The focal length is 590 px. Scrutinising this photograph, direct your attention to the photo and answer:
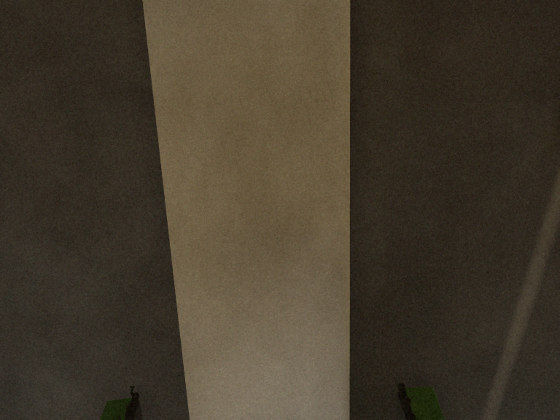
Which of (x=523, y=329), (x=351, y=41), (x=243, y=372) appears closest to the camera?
(x=243, y=372)

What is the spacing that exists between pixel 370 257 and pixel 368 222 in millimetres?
11

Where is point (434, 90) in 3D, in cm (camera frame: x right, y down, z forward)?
(4.1, -3.2, 15.7)

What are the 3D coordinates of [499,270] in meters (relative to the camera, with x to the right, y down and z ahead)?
(0.065, 0.018, 0.174)

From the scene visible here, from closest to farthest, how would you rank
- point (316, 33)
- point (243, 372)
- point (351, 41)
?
point (316, 33) < point (243, 372) < point (351, 41)

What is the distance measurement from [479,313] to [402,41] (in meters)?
0.085

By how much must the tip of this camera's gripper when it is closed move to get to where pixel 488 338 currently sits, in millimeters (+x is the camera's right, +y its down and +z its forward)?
(67, -13, 27)

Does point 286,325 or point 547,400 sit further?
point 547,400

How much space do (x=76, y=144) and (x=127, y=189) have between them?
0.062 ft

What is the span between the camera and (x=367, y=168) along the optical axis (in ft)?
0.542

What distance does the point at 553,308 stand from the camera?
0.582 feet

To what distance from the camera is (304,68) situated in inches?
4.07

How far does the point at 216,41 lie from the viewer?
101 mm

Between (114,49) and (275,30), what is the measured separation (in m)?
0.072

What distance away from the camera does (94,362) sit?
0.192 meters

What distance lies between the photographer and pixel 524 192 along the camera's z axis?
0.165 m

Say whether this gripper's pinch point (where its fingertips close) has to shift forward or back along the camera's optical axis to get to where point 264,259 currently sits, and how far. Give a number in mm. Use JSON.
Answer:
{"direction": "back", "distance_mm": 40}

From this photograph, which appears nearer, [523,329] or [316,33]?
[316,33]

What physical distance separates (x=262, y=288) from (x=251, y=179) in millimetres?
23

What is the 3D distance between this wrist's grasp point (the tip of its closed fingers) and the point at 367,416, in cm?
5.2

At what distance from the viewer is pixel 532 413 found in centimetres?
19.1

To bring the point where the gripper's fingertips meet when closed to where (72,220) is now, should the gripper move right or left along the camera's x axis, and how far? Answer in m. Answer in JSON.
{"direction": "left", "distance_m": 0.059}

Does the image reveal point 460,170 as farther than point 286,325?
Yes

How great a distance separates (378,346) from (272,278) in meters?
0.081

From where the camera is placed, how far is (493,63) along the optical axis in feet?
0.505

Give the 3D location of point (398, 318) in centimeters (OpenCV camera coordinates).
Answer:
(3.6, 3.3, 18.1)

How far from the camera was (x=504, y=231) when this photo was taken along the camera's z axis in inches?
6.68
